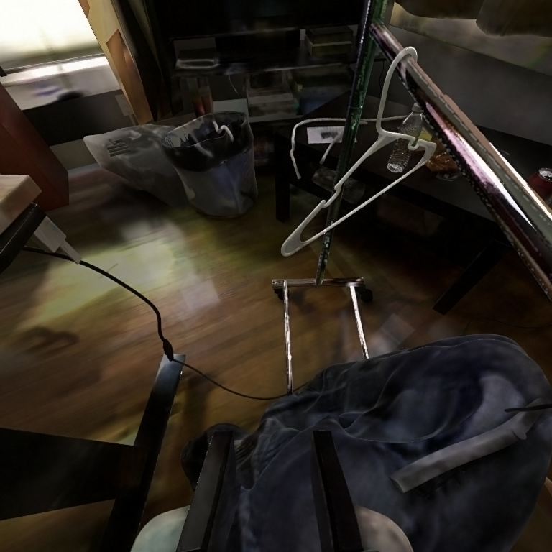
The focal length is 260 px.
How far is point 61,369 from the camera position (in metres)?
0.977

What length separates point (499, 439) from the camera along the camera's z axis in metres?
0.162

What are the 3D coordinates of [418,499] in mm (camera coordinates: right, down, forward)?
(86, 135, 159)

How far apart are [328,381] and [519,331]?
92.1cm

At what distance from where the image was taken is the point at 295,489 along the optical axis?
16.2 centimetres

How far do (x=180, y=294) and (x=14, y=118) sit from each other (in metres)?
1.245

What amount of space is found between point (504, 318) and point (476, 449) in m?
1.202

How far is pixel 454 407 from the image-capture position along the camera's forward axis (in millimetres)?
226

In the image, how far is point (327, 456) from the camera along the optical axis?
0.083m

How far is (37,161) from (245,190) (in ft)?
3.566

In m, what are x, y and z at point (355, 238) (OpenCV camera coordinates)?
(0.397, -0.185, 1.318)

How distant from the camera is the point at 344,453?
0.571 feet

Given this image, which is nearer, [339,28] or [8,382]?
[8,382]

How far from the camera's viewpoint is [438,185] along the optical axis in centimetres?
84.5

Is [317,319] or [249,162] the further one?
[249,162]

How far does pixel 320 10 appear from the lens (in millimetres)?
1253

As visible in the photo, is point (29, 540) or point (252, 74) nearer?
point (29, 540)
